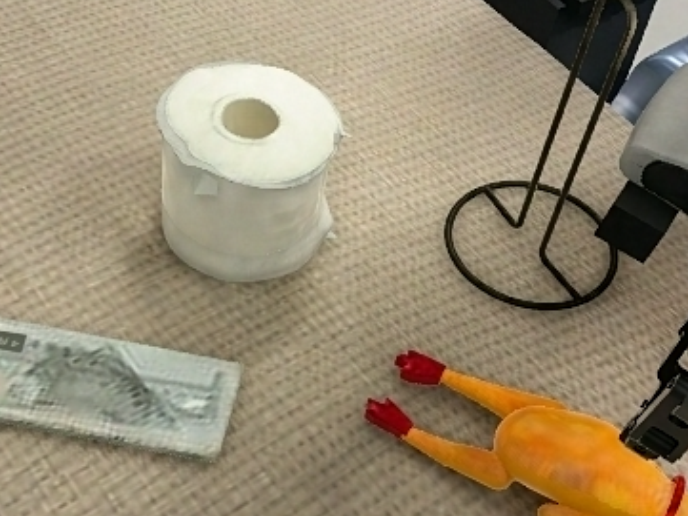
The point at column 429, row 465 lies at roughly 79 centimeters from the camera.
The orange rubber chicken at column 559, row 448 lies at roughly 75 centimeters from the camera.
The black paper towel holder at column 626, row 2 lies at roughly 75 centimeters from the camera.
